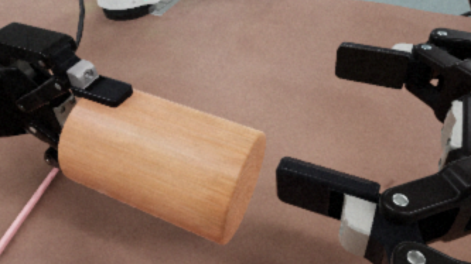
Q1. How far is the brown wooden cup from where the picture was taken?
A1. 22 centimetres

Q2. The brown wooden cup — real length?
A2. 14 centimetres

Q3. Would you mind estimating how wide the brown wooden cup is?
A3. 8 centimetres

